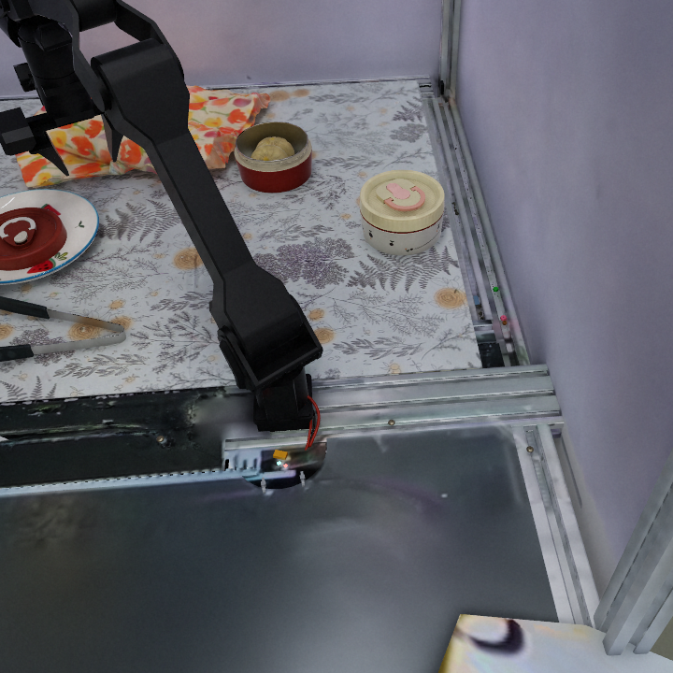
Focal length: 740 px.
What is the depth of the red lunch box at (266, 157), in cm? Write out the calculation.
True size: about 11.7 cm
Endpoints: (234, 157), (312, 157)
Apparent size = 312 - 234 = 78 px
Depth = focal length * true size / apparent size = 740 * 11.7 / 78 = 111.0 cm
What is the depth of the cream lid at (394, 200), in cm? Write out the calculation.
True size: about 11.4 cm
Endpoints: (359, 200), (443, 200)
Apparent size = 443 - 359 = 84 px
Depth = focal length * true size / apparent size = 740 * 11.4 / 84 = 100.4 cm
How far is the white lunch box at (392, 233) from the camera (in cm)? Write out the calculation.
True size: about 11.0 cm
Endpoints: (362, 233), (441, 233)
Apparent size = 441 - 362 = 79 px
Depth = focal length * true size / apparent size = 740 * 11.0 / 79 = 103.0 cm
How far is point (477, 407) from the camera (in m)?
0.851
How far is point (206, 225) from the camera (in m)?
0.721
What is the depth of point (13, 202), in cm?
109.3
